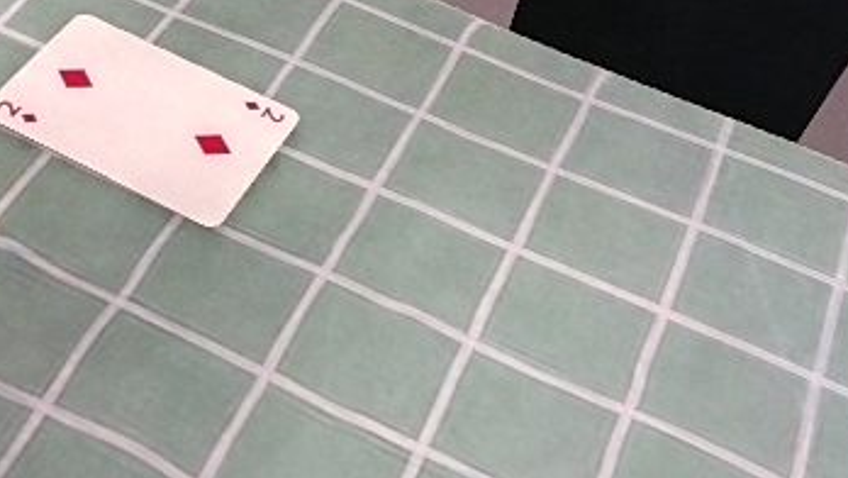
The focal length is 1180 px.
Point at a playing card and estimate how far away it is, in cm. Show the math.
Position in the image: (188, 123)
Edge pixels: (32, 59), (258, 173)
Span in the image = √((258 - 32)² + (173 - 59)²) = 253 px
Actual span ≈ 8.6 cm
Distance from the camera = focal length · actual span / span in the image = 1180 · 8.6 / 253 = 40.1 cm
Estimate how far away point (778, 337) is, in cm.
35.2
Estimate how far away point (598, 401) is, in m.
0.33
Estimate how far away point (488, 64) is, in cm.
41.7
